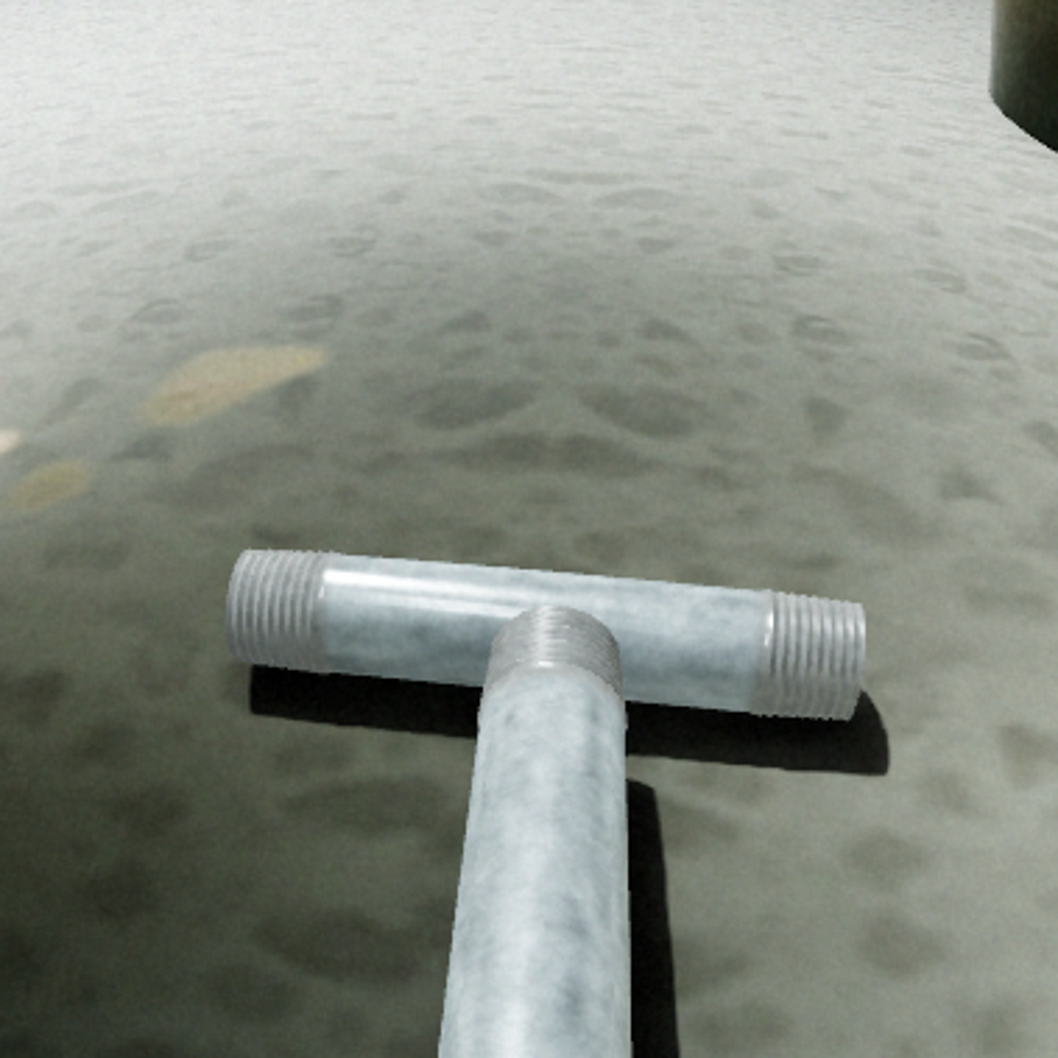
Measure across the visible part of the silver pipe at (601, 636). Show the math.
Actual size ~ 9.9 cm
Opposite edges: (226, 600), (864, 662)
Size in the image = sqrt((864 - 226)**2 + (662 - 600)**2) = 641 px
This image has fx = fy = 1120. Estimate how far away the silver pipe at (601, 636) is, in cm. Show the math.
Distance = focal length * actual size / size in the image = 1120 * 9.9 / 641 = 17.3 cm
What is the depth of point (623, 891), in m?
0.120
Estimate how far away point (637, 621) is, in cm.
16.6
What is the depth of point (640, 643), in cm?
16.6
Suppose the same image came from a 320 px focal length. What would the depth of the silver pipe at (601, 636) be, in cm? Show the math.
Distance = focal length * actual size / size in the image = 320 * 9.9 / 641 = 4.9 cm
